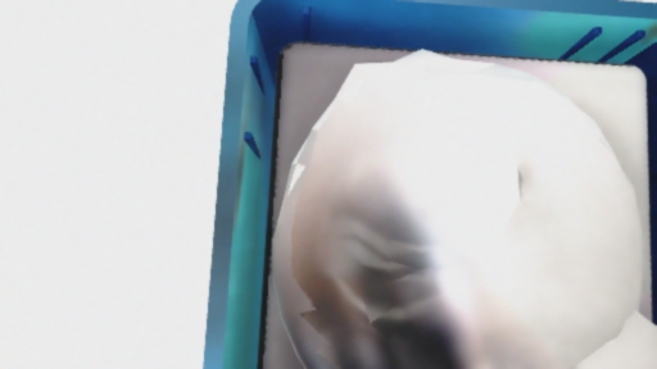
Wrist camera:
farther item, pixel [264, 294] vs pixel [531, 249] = pixel [264, 294]
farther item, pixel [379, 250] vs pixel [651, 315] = pixel [651, 315]
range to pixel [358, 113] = 16 cm
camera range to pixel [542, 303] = 14 cm
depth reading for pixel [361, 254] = 15 cm
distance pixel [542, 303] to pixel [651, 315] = 8 cm
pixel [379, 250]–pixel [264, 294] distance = 6 cm
